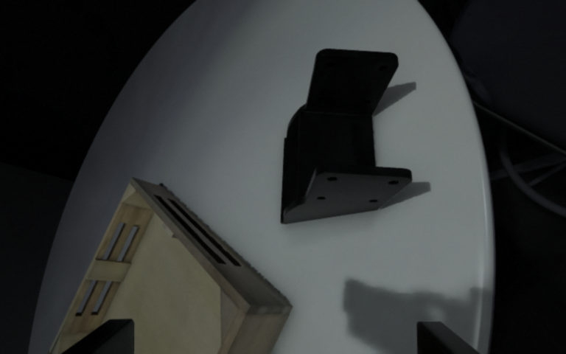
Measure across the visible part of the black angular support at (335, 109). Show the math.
Actual span: about 12.1 cm
Edges: (328, 48), (348, 214)
Span in pixels = sqrt((348 - 328)^2 + (214 - 48)^2) = 167 px
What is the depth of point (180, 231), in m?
0.317
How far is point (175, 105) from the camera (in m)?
0.544
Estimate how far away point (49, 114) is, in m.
1.180
